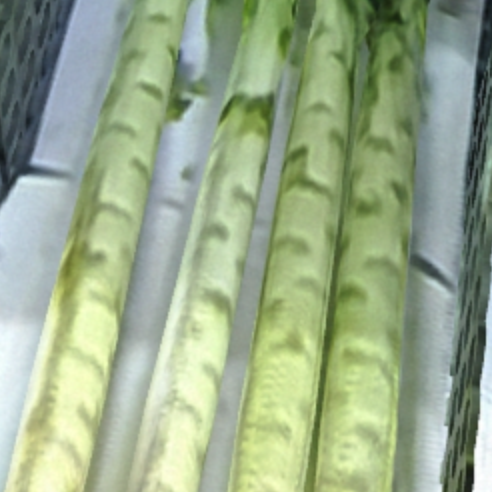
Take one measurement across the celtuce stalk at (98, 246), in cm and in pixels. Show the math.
Physical span ≈ 4.0 cm
Endpoints: (66, 238), (133, 256)
Apparent span = √((133 − 66)² + (256 − 238)²) = 69 px
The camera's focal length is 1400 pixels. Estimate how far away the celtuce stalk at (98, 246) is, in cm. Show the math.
Distance from the camera = focal length × physical span ÷ apparent span = 1400 × 4.0 ÷ 69 = 81.2 cm
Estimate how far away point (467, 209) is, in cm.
88.9
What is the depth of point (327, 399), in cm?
78.2
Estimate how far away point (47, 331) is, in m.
0.772
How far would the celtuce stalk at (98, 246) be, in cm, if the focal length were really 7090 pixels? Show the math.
Distance from the camera = focal length × physical span ÷ apparent span = 7090 × 4.0 ÷ 69 = 411.0 cm
